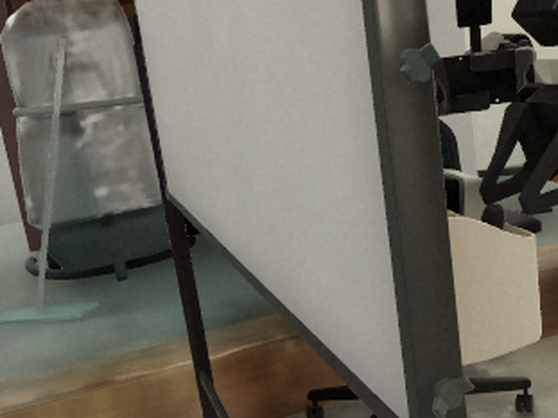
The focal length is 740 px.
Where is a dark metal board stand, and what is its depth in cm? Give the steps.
Pixel: (397, 56)
Endpoints: (393, 270), (452, 263)
Size in pixels = sqrt((452 - 393)**2 + (270 - 263)**2) = 59 px
Real size ~ 3.7 cm
Depth = focal length * real size / size in pixels = 740 * 3.7 / 59 = 46.4 cm
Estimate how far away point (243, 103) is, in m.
0.80
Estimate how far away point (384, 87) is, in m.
0.43
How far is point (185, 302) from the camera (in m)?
1.68
